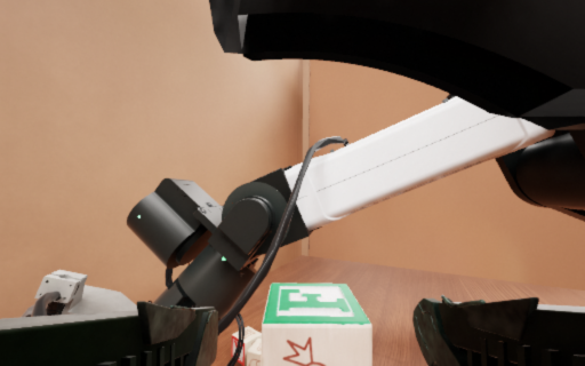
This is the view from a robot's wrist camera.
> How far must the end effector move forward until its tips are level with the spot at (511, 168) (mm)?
131 mm
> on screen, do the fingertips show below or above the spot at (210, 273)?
below
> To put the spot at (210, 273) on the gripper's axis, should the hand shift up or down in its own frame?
down
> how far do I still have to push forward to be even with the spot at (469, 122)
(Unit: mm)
85 mm
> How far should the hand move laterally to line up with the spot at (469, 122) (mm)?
right: 118 mm
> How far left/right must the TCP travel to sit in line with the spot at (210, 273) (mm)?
left: 78 mm
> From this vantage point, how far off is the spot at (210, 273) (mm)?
206 mm
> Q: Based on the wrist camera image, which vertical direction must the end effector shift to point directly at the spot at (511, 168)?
up
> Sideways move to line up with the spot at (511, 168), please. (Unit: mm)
right: 188 mm
